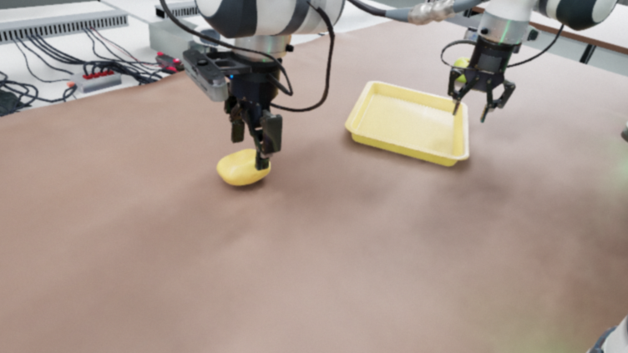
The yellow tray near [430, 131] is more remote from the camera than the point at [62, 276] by 48.9 centimeters.
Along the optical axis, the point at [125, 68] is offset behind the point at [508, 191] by 14.6 centimeters.
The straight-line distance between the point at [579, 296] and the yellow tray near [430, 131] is 49.2 centimeters.
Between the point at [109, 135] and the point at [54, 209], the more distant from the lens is the point at [109, 135].
